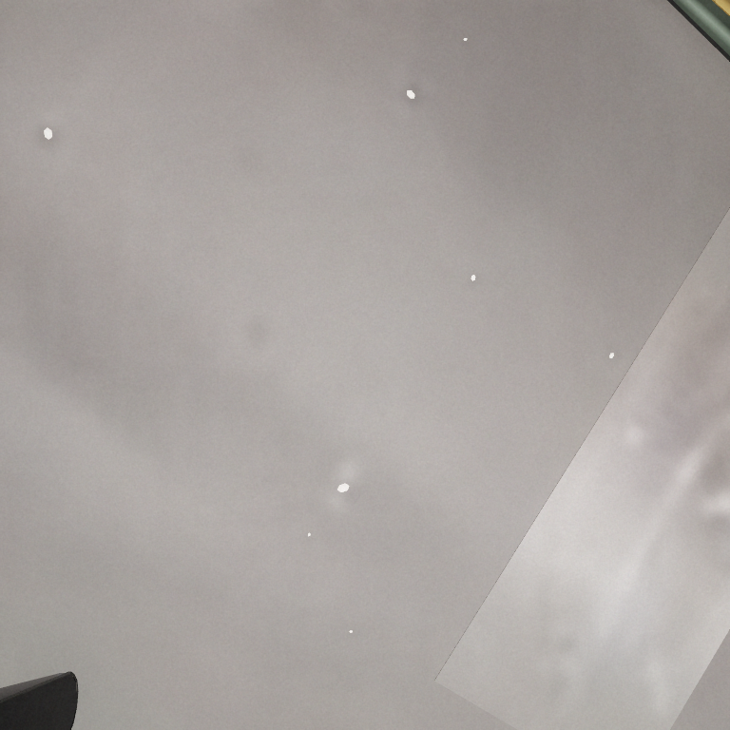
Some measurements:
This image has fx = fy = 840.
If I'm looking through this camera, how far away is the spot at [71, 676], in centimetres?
Approximately 11.0 cm.
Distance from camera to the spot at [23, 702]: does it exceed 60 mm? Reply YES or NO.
YES.
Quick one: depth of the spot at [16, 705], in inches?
Approximately 3.6 in.
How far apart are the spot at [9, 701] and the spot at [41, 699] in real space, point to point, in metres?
Approximately 0.009 m.
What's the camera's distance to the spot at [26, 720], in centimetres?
Approximately 9.5 cm.
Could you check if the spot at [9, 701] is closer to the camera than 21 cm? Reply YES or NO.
YES.
